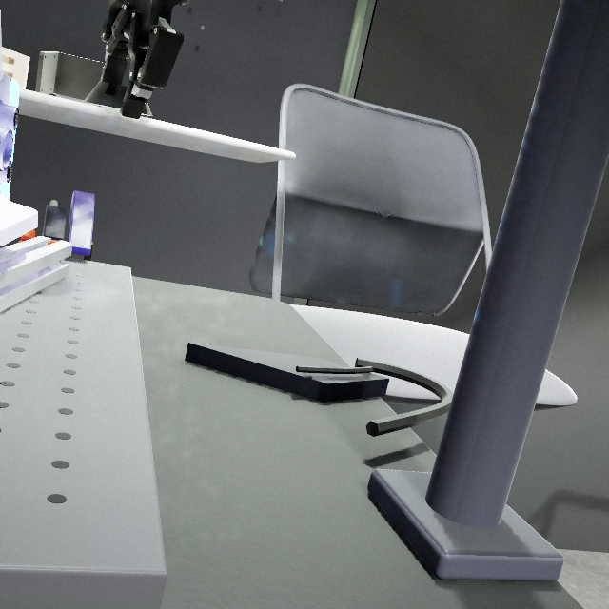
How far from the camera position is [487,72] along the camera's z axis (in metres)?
2.063

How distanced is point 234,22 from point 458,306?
1.002 m

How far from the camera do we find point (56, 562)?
0.690ft

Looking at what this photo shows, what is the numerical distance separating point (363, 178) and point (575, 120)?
1243 mm

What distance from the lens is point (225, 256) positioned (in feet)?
6.657

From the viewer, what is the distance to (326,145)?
4.833ft

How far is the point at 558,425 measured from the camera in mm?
2401

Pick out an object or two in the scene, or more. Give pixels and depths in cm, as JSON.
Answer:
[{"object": "thin dark slab", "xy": [263, 372], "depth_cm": 45.7}, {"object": "chair", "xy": [382, 194], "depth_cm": 151.1}]

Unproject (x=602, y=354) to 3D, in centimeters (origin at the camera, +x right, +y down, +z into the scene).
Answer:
(94.0, 15.7, 237.8)

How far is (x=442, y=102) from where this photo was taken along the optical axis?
2.051 meters

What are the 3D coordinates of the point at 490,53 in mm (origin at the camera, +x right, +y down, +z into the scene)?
(506, -682, 2052)

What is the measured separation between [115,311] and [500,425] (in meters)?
0.285

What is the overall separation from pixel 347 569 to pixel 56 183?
1.821m

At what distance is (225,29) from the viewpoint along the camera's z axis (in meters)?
1.902

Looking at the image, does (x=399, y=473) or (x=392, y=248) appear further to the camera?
(x=392, y=248)

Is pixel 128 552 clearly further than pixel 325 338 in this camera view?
No

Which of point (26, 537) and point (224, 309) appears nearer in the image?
point (26, 537)

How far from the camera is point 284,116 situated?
4.653 ft
